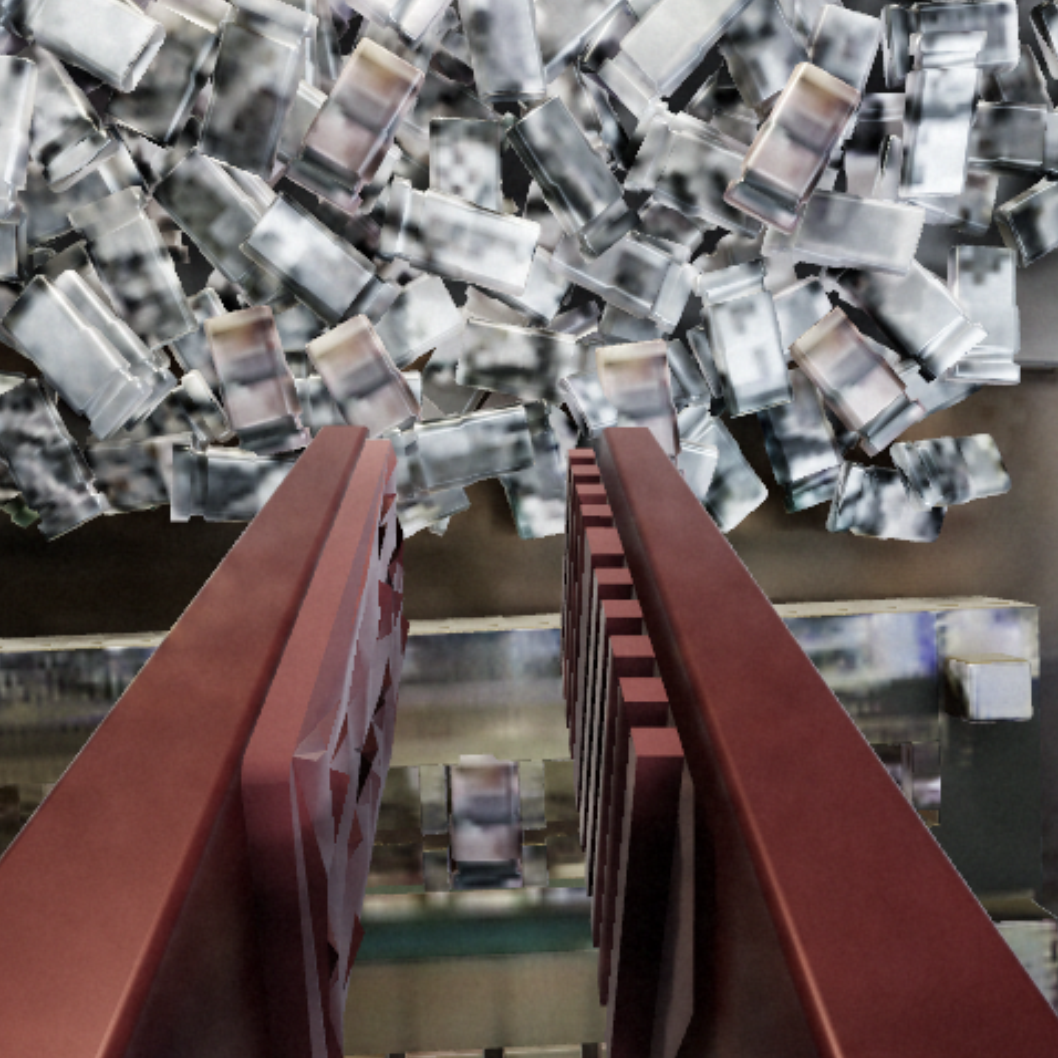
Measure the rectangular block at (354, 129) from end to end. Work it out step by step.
Real size ≈ 1.8 cm
Edges: (316, 196), (398, 55)
Apparent size = √((398 − 316)² + (196 − 55)²) = 163 px
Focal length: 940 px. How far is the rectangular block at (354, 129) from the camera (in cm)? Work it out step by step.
Depth = focal length × real size / apparent size = 940 × 1.8 / 163 = 10.4 cm
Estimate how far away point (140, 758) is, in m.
0.04
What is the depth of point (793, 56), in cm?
10.6
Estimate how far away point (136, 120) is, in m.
0.10
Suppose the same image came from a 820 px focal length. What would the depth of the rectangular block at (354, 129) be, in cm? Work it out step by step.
Depth = focal length × real size / apparent size = 820 × 1.8 / 163 = 9.1 cm
